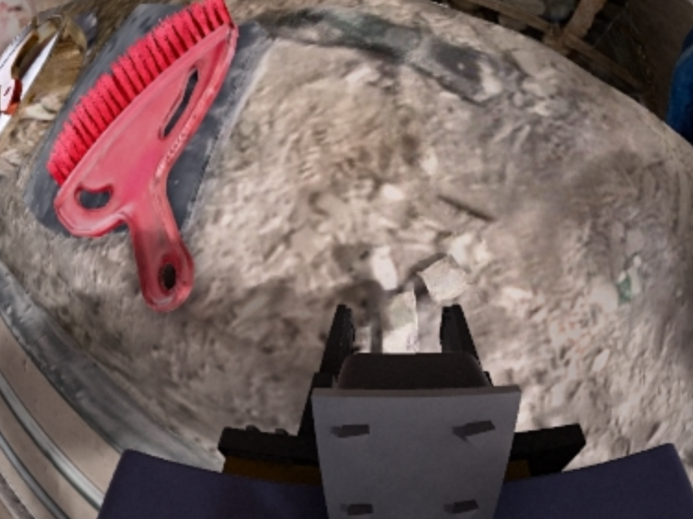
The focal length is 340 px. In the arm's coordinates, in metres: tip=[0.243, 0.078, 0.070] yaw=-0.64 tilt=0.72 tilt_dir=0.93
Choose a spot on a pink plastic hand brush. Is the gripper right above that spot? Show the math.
Pink plastic hand brush: at (135, 93)
Where the gripper would land: (397, 319)
Gap right in the image ≈ -0.178 m
Gap up in the image ≈ 0.145 m
Image right, in the arm's axes = (cos(yaw), sin(yaw)) = (cos(-0.64), sin(-0.64)) = (0.802, -0.597)
Image up, in the arm's axes = (-sin(yaw), cos(yaw)) = (0.597, 0.802)
Move = gap right * image right + gap up * image up = -0.178 * (0.802, -0.597) + 0.145 * (0.597, 0.802) = (-0.056, 0.223) m
New position = tip + move = (0.243, 0.078) + (-0.056, 0.223) = (0.187, 0.301) m
Distance to move = sqrt((-0.056)^2 + 0.223^2) = 0.230 m
Lined up (within 0.02 m)? 0.230 >= 0.02, so no
